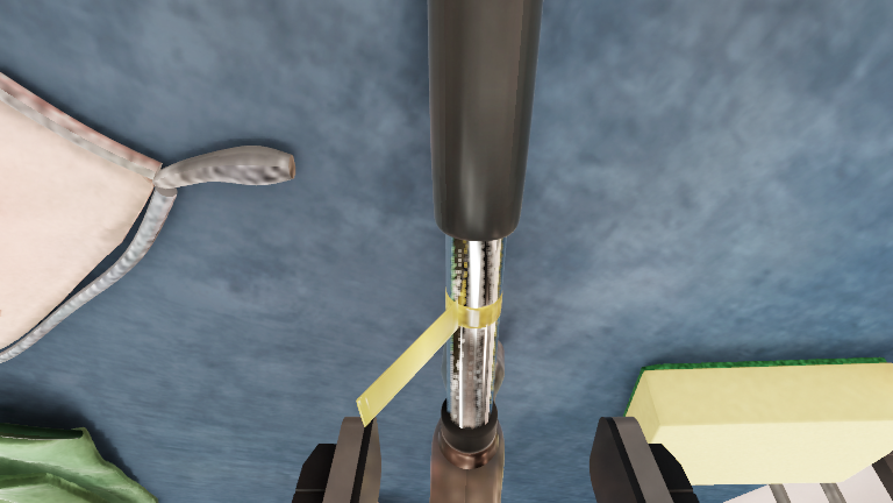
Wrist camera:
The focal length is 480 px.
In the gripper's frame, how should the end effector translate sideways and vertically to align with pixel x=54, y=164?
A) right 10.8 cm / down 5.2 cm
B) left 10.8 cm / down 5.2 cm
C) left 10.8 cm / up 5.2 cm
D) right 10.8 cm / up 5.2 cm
C)

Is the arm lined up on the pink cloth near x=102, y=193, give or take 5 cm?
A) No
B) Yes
A)

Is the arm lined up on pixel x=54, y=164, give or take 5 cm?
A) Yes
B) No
B)

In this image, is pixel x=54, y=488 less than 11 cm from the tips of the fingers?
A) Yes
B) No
B)

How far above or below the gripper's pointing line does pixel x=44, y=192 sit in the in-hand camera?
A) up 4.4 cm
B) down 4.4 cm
A)

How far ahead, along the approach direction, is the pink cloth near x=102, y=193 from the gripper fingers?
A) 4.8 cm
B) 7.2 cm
A)

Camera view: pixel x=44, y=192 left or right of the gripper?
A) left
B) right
A)

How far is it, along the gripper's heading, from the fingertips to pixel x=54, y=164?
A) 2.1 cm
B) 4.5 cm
B)

